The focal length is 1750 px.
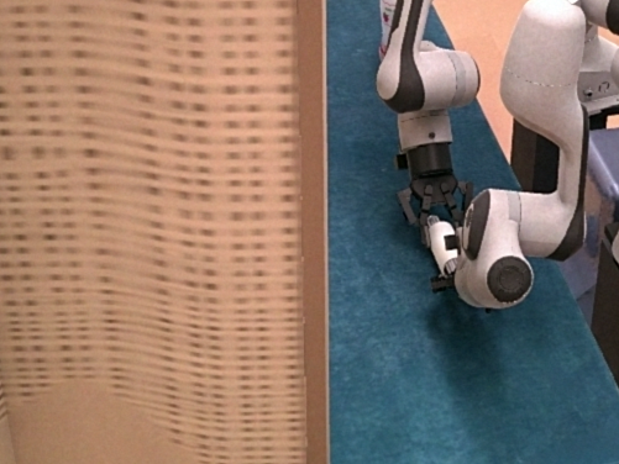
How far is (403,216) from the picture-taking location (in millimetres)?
3082

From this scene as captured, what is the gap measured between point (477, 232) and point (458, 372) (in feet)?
0.88

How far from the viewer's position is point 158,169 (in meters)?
2.11

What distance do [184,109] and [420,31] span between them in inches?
34.97

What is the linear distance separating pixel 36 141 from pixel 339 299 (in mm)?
914

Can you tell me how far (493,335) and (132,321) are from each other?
0.77 metres

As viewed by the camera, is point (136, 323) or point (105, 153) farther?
point (136, 323)

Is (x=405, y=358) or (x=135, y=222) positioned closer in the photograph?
(x=135, y=222)

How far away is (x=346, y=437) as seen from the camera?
2664 millimetres

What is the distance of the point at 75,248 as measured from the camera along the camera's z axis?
7.265 ft

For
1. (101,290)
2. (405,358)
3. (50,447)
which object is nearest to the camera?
(101,290)

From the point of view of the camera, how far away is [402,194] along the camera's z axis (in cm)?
297.6

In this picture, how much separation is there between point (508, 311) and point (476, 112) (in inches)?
22.38

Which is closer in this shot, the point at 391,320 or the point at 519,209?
the point at 519,209

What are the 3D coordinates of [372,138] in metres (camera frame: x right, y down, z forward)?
(0.117, -0.174, 3.263)

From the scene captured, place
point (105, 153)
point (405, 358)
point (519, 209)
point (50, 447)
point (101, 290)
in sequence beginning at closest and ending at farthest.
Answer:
point (105, 153), point (101, 290), point (50, 447), point (519, 209), point (405, 358)

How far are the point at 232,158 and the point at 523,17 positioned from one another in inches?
23.76

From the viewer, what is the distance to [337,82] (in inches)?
134.25

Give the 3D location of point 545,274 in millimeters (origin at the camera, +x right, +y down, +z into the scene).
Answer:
(399, 72, 2955)

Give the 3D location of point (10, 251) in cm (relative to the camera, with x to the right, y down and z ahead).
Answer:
(-37.6, 2.4, 221.6)

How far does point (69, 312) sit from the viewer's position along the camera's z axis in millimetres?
2282

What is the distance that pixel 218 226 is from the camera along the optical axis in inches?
84.35

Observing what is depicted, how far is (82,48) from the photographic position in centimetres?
202.4
